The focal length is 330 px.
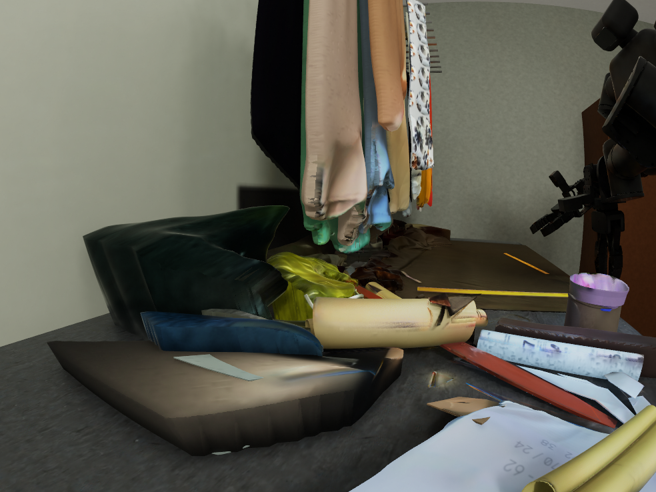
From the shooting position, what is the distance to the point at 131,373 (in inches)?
10.28

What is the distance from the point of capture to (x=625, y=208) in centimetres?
150.1

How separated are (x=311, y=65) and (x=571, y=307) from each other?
1.837ft

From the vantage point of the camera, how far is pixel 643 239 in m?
1.461

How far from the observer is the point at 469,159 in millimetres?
2348

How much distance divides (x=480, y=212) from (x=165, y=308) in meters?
2.447

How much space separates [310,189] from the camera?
496mm

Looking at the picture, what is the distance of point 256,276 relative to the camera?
0.392 m

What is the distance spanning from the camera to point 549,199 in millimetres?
2134

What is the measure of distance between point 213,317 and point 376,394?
20.0 cm

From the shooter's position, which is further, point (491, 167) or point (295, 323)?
point (491, 167)

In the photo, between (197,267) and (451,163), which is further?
(451,163)

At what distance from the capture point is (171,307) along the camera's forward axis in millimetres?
383

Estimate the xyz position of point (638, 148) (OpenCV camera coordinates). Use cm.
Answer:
(46.8, -14.6, 32.6)

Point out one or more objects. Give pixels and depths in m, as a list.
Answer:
- blue folded slab [186, 330]: 0.330 m
- dark green bag [175, 259]: 0.374 m
- long yellow ruler [549, 294]: 0.672 m
- pale pink fabric [343, 173]: 0.559 m
- beige roll [328, 319]: 0.357 m
- black-patterned white fabric [421, 133]: 1.054 m

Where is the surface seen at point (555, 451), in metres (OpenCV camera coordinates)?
(0.159, 0.143, 0.160)

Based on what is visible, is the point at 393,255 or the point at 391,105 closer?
the point at 391,105

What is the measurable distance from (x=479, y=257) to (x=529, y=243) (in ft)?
4.628
